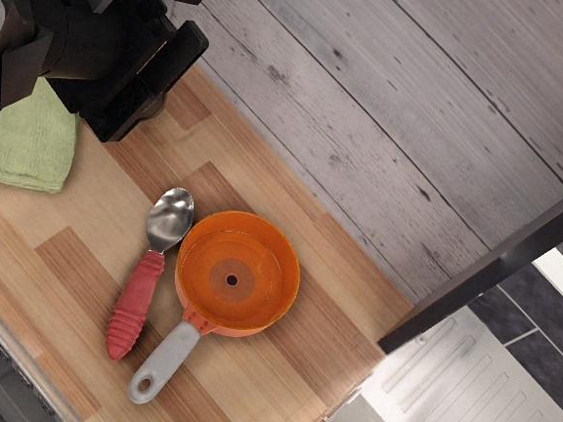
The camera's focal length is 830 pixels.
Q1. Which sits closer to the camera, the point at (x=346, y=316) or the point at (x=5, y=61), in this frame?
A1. The point at (x=5, y=61)

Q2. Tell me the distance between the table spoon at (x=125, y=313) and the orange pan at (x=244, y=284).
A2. About 0.093 m

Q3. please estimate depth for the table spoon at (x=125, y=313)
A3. About 0.560 m

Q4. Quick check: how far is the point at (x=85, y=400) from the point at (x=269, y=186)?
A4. About 0.216 m

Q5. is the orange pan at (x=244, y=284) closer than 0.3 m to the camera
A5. No

